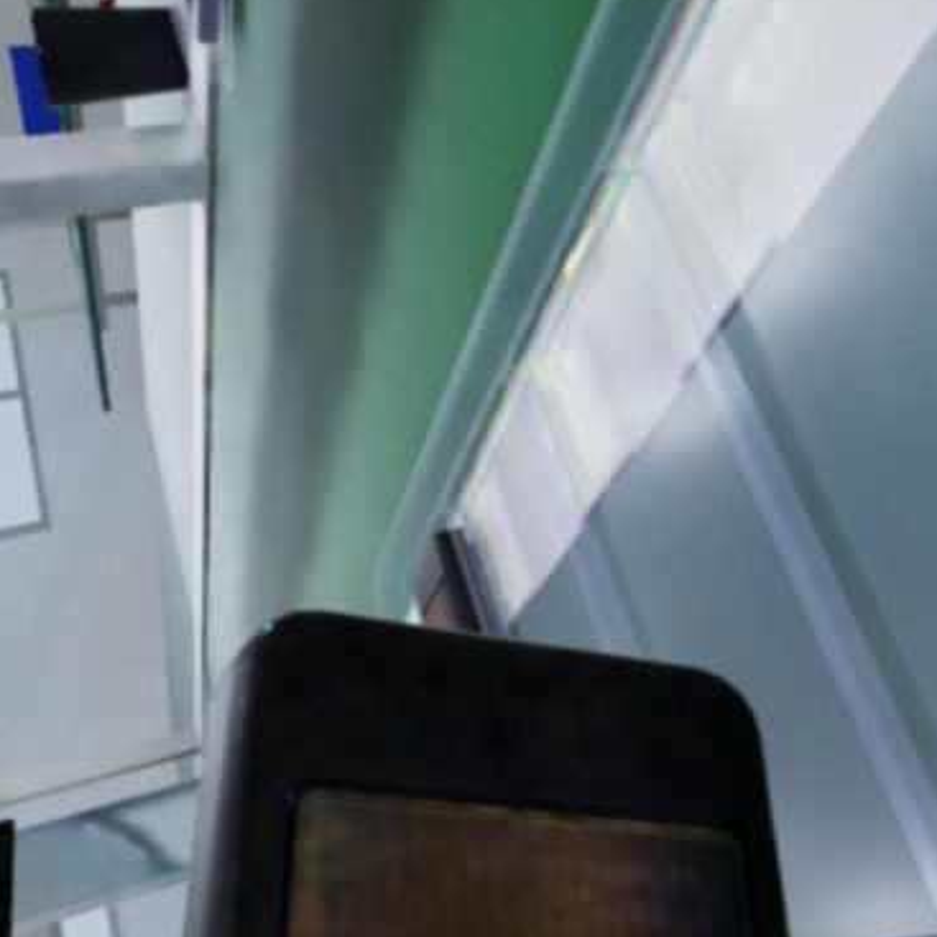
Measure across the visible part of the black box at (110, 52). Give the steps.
True size: about 6.3 cm
Edges: (104, 8), (117, 99)
Size in pixels = sqrt((117 - 104)^2 + (99 - 8)^2) = 92 px
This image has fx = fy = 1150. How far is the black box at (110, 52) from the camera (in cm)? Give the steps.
Depth = focal length * true size / size in pixels = 1150 * 6.3 / 92 = 78.8 cm
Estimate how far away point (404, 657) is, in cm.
10.4
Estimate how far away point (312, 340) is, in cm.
65.0
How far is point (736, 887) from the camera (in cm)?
10.7
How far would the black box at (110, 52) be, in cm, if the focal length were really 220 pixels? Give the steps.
Depth = focal length * true size / size in pixels = 220 * 6.3 / 92 = 15.1 cm
